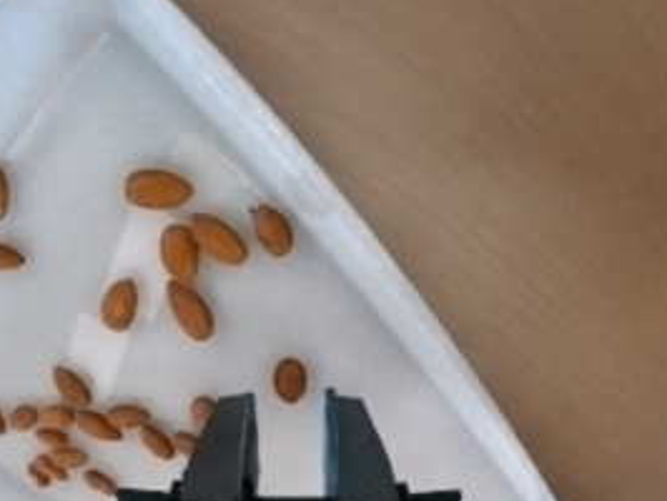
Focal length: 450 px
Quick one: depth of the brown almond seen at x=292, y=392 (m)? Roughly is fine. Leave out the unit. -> 0.15
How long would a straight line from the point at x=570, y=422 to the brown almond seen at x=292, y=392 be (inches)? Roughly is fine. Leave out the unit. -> 5
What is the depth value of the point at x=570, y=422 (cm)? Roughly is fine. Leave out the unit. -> 19
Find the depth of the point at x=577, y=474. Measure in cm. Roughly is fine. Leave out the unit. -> 21
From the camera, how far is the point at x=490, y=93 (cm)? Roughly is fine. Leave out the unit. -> 13
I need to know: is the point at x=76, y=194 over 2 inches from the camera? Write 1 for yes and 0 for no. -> 1
